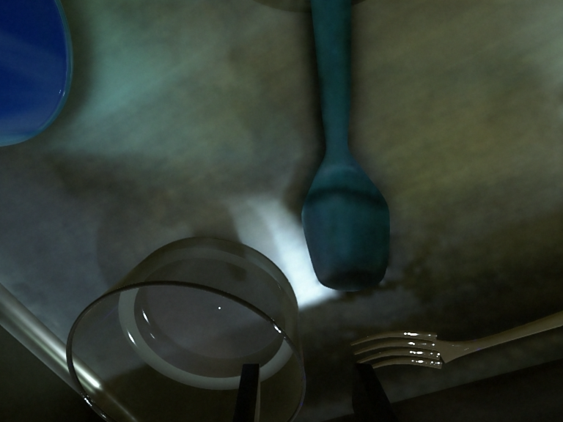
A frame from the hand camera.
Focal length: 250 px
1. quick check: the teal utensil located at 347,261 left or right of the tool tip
right
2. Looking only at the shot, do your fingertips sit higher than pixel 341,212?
no
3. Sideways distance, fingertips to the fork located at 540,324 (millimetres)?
right by 128 millimetres
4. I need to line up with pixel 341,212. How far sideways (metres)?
right by 0.019 metres
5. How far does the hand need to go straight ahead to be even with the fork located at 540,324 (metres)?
0.027 metres
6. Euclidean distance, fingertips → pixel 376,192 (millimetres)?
89 millimetres
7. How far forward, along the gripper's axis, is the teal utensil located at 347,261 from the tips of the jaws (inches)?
1.2 inches
